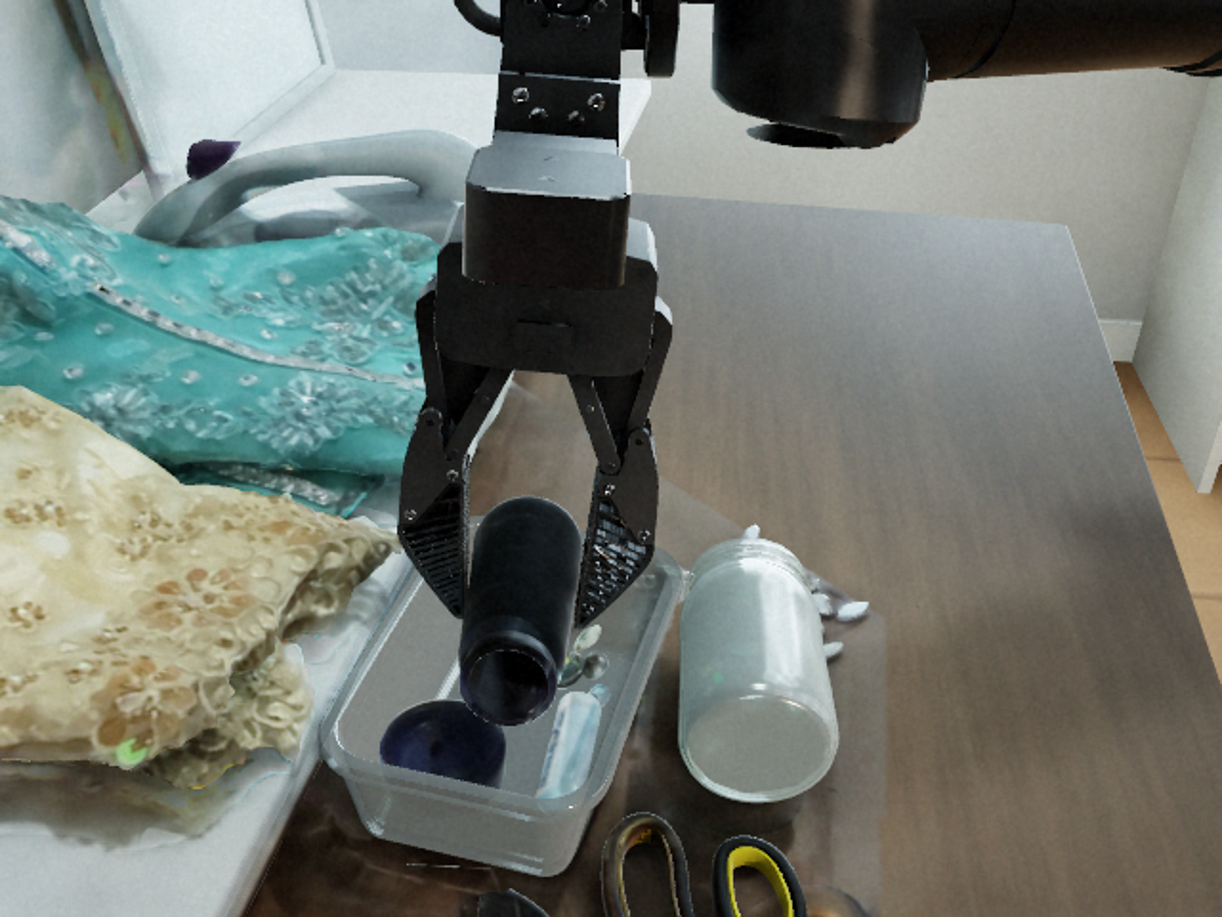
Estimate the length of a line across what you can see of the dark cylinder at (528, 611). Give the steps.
Real span ≈ 4.3 cm
Opposite edges: (466, 603), (572, 618)
Apparent span = √((572 − 466)² + (618 − 603)²) = 107 px
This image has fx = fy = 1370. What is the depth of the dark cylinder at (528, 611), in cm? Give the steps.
Depth = focal length × real span ÷ apparent span = 1370 × 4.3 ÷ 107 = 55.1 cm
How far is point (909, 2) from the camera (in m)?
0.450
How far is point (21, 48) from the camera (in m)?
0.912
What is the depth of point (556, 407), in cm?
85.2
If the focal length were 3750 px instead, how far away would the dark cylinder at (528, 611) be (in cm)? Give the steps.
Depth = focal length × real span ÷ apparent span = 3750 × 4.3 ÷ 107 = 150.7 cm
